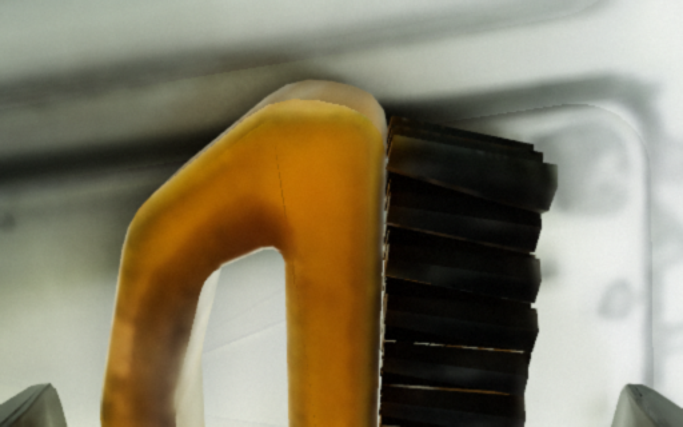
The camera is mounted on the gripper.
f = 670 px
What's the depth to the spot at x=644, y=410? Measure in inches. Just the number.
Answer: 3.5
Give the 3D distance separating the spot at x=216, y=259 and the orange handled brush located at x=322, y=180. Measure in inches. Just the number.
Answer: 0.7
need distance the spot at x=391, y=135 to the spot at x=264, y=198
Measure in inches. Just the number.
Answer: 0.7
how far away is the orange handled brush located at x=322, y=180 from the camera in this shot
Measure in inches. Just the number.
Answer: 3.2
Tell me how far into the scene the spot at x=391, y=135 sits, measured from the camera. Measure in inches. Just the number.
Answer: 3.4
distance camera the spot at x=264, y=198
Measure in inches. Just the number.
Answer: 3.3
